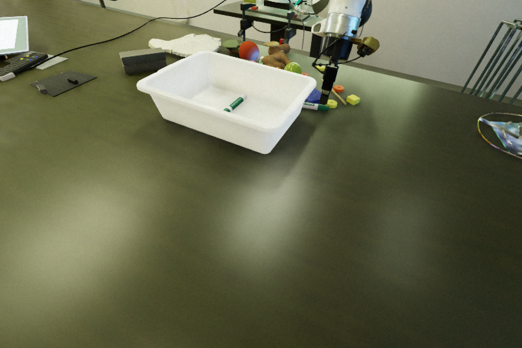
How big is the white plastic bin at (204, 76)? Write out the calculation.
True size: about 36.2 cm
Edges: (159, 70), (295, 118)
Size in the image = sqrt((295 - 159)^2 + (118 - 70)^2) = 144 px
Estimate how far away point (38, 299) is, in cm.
35.4
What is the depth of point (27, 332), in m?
0.327
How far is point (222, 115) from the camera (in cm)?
53.8
